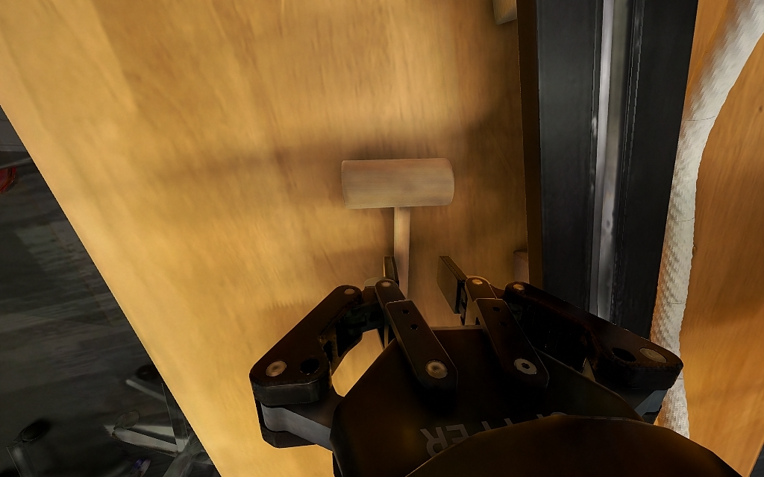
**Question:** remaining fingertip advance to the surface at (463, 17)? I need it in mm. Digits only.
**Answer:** 19

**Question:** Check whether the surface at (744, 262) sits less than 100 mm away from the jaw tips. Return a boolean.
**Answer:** False

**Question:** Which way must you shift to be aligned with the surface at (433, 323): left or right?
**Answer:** right

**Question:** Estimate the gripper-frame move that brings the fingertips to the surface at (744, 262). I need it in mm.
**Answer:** 289 to the right, 12 down, 23 forward

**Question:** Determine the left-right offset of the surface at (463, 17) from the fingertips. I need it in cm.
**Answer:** 2.5 to the right

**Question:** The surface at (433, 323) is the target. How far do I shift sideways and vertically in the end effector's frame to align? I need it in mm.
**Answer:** 20 to the right, 58 down

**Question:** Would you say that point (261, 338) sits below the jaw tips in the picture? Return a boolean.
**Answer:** True

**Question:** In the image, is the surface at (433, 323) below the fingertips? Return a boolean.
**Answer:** True

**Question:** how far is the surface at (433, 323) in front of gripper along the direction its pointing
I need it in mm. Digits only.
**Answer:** 15

